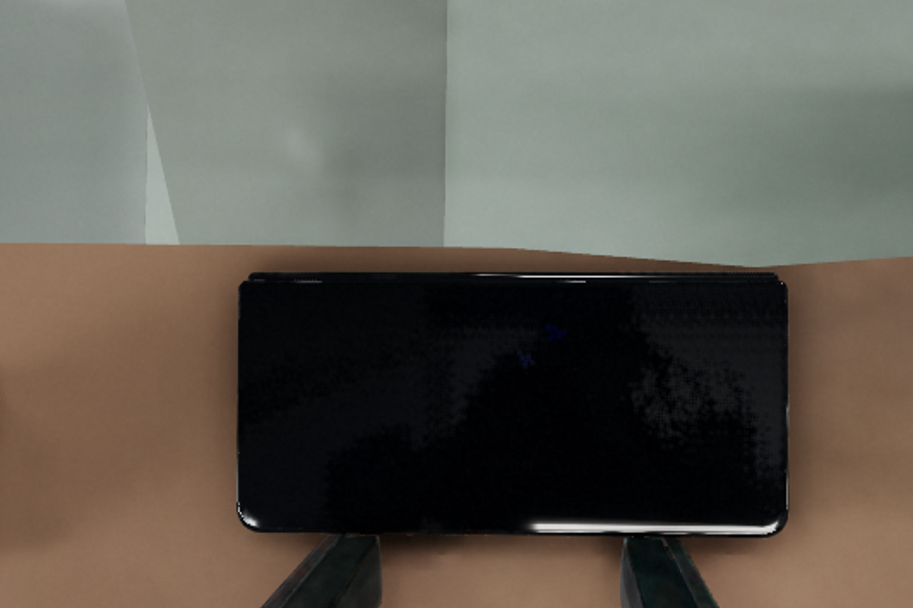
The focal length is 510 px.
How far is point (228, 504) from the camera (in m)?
0.16
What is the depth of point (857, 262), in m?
0.16
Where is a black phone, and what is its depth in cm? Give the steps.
Pixel: (458, 418)
Opposite edges: (236, 405), (787, 405)
Size in the image = 787 - 236 = 551 px
Actual size ~ 15.5 cm
Distance = focal length * actual size / size in the image = 510 * 15.5 / 551 = 14.3 cm
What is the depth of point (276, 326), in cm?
14.6
